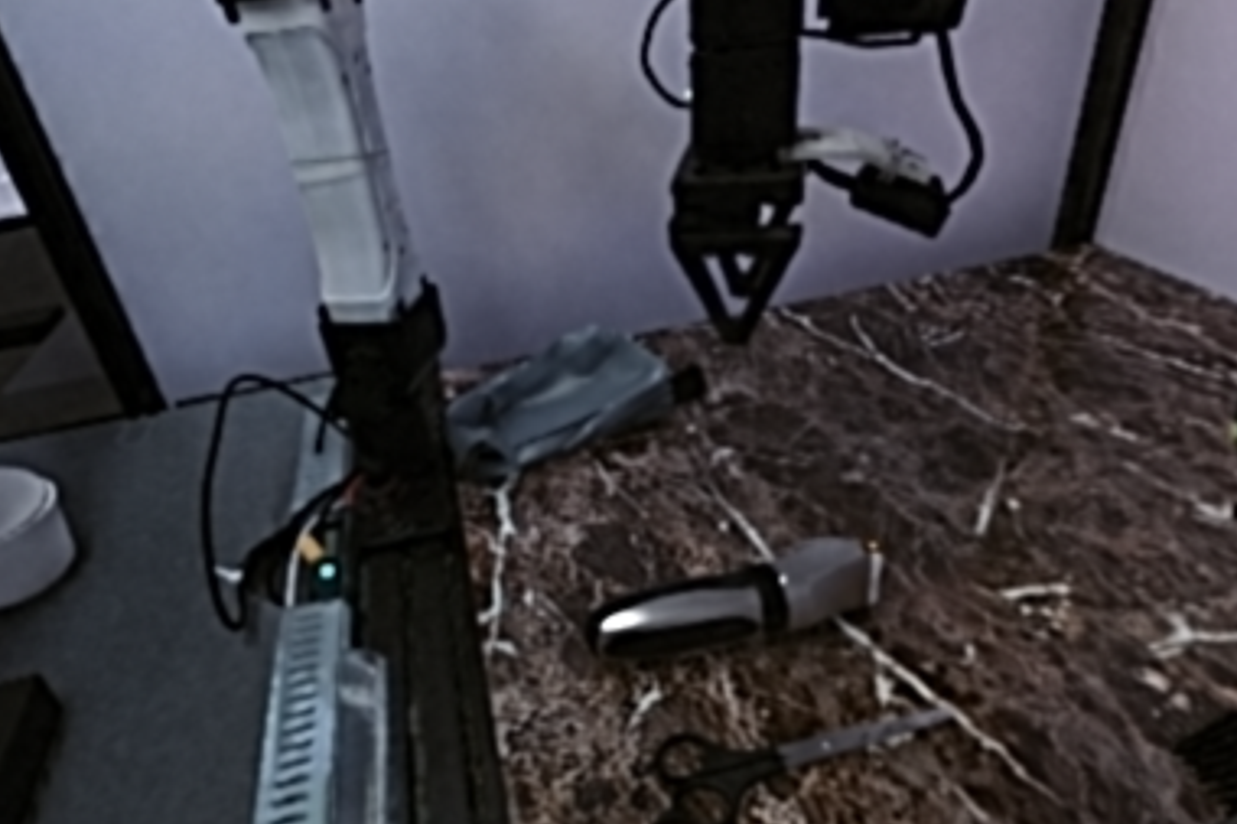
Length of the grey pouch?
about 7.5 inches

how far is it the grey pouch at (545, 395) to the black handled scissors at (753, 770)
about 15.4 inches

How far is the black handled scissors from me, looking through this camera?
about 15.0 inches

